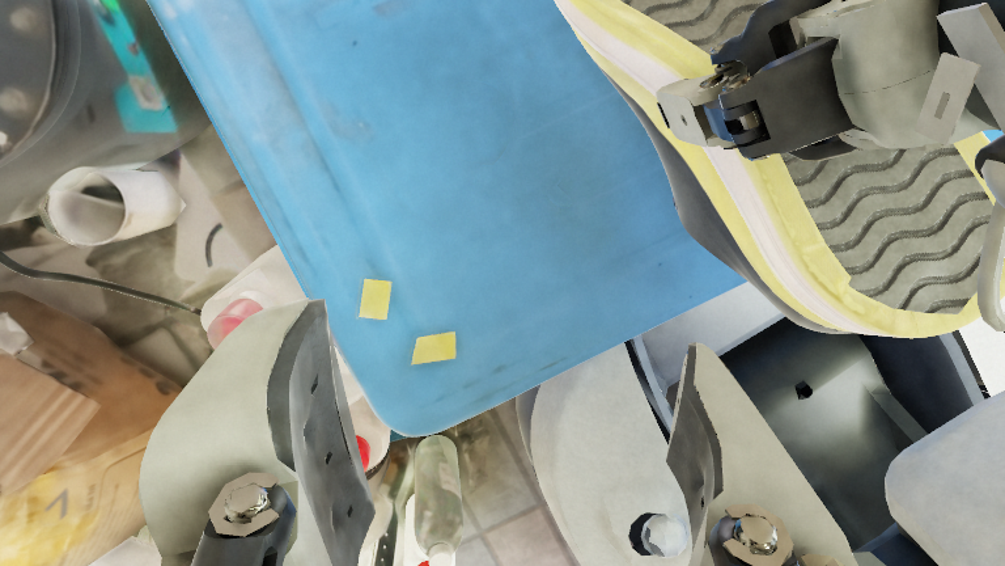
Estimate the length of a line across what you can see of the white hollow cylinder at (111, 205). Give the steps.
Real size ≈ 8.1 cm
Edge pixels: (101, 171), (121, 240)
Size in pixels = sqrt((121 - 101)^2 + (240 - 171)^2) = 72 px
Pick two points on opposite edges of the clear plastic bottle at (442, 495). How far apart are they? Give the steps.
Real size ≈ 6.4 cm
Edge pixels: (415, 495), (461, 495)
Size in pixels = 461 - 415 = 46 px
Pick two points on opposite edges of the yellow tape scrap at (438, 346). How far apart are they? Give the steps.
Real size ≈ 2.5 cm
Edge pixels: (414, 350), (455, 344)
Size in pixels = sqrt((455 - 414)^2 + (350 - 344)^2) = 41 px
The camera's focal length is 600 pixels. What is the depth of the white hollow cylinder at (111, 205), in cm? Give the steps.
Depth = focal length * real size / size in pixels = 600 * 8.1 / 72 = 67.5 cm
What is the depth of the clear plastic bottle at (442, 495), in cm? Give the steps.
Depth = focal length * real size / size in pixels = 600 * 6.4 / 46 = 83.5 cm
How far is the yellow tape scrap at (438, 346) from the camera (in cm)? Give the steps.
Depth = focal length * real size / size in pixels = 600 * 2.5 / 41 = 36.6 cm
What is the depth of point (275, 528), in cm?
7.2
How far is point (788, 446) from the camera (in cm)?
70.5
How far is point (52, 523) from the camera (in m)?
0.64
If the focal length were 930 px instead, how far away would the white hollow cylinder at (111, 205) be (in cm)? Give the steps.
Depth = focal length * real size / size in pixels = 930 * 8.1 / 72 = 104.6 cm
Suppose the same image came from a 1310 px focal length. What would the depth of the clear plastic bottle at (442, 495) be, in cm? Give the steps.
Depth = focal length * real size / size in pixels = 1310 * 6.4 / 46 = 182.3 cm
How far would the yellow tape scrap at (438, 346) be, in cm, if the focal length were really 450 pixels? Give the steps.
Depth = focal length * real size / size in pixels = 450 * 2.5 / 41 = 27.4 cm
